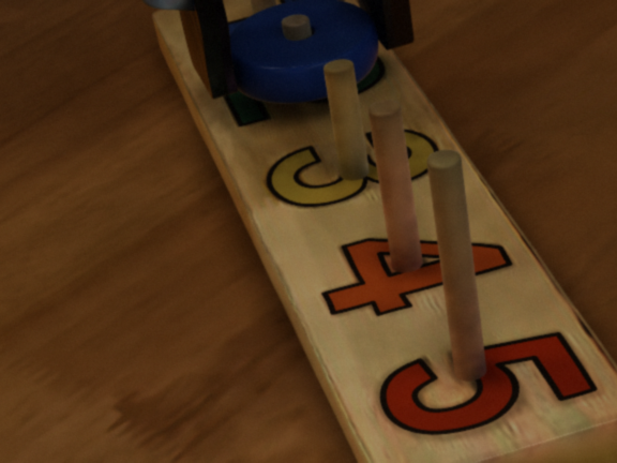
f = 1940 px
Of point (391, 277) and point (403, 85), the camera is closer to point (391, 277).
Point (246, 2) appears at a camera distance of 53.8 centimeters.
From the lens, point (83, 16) is about 57.2 centimeters away.
Point (365, 40) sits 47.3 centimeters from the camera.
As the crow flies, point (83, 16) to point (528, 247) is 19.9 centimeters.
